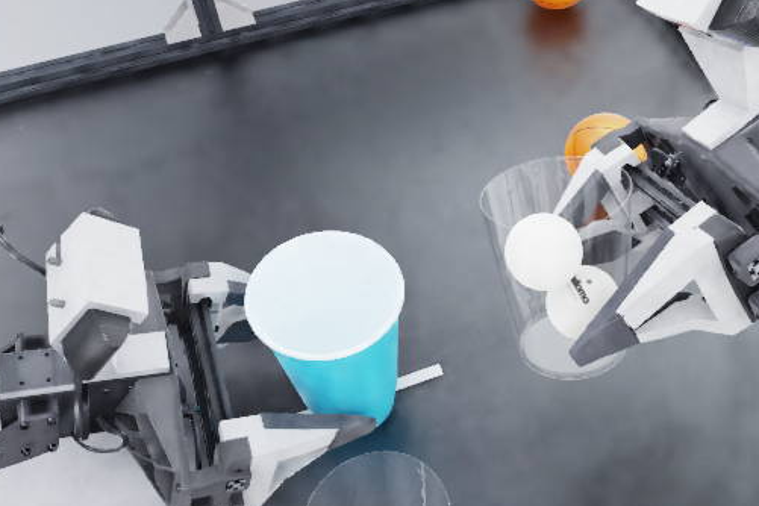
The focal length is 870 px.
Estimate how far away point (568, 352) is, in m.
0.42
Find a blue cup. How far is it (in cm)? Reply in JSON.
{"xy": [303, 300], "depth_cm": 55.0}
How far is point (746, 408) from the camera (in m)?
0.57
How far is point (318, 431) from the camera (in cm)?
48.9
